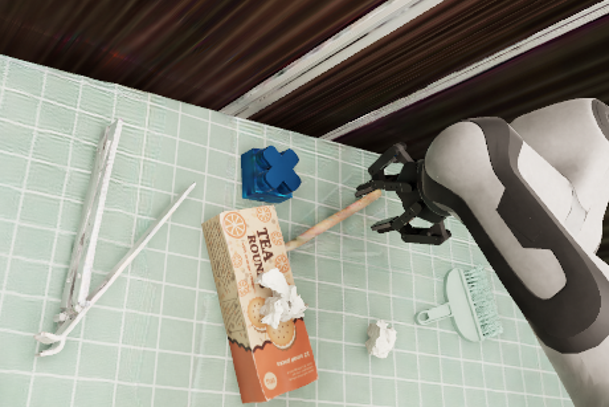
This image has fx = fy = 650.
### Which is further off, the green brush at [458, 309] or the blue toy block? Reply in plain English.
The green brush, it's more distant.

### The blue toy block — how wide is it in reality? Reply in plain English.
roughly 7.9 cm

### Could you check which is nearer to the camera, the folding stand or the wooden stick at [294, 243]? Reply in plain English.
The closer one is the folding stand.

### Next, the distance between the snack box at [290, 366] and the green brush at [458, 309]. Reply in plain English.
They're about 38.5 cm apart.

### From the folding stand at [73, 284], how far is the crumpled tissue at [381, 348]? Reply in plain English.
44.8 cm or so.

